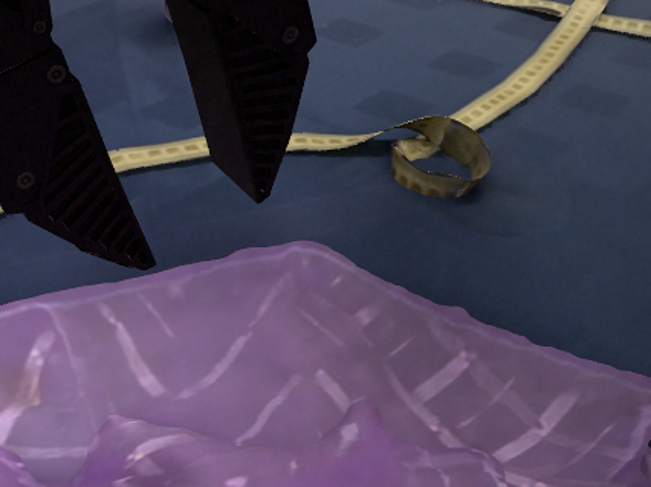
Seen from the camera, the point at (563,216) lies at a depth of 0.467 metres.
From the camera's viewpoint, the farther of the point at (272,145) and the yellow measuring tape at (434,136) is the yellow measuring tape at (434,136).
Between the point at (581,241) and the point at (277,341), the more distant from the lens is the point at (581,241).
